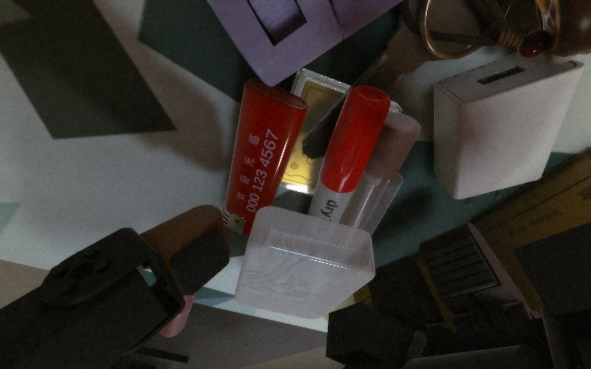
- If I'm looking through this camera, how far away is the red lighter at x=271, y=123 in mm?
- It's roughly 83 mm from the lens.
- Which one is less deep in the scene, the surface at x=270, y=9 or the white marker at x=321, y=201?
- The surface at x=270, y=9, it seems.
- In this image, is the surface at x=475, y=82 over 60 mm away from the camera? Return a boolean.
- True
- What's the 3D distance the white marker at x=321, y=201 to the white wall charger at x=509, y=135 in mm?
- It comes to 72 mm.
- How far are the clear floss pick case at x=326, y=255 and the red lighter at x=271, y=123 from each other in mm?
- My estimate is 56 mm.
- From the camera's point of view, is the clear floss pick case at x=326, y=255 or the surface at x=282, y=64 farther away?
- The clear floss pick case at x=326, y=255 is farther.
